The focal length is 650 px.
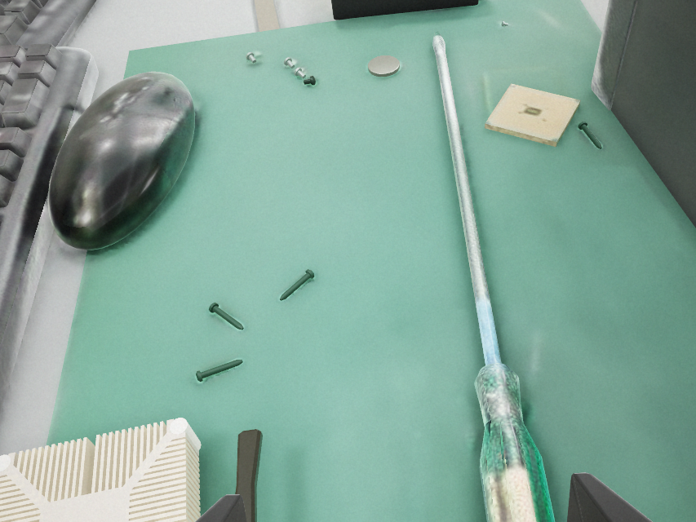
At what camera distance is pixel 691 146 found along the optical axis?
28.9 cm

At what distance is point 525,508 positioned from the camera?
0.206 m

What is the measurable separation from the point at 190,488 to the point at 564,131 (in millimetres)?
259

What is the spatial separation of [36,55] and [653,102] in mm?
356

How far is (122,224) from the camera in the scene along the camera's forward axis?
0.325 m

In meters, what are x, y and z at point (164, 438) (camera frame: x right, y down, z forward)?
(-0.065, 0.063, 0.232)

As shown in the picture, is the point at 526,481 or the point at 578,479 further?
the point at 526,481

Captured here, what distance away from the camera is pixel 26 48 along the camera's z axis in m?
0.426

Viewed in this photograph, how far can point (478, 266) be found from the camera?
28.4 cm

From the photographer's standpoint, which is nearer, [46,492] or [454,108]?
[46,492]

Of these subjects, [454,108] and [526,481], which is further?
[454,108]

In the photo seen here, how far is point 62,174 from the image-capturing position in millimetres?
333

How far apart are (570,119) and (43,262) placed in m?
0.287

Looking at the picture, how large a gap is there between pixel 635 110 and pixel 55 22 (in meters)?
0.392

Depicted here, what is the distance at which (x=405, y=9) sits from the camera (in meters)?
0.444

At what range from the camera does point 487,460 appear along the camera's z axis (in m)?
0.222

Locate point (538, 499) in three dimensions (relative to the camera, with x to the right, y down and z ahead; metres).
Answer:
(0.062, 0.078, 0.210)
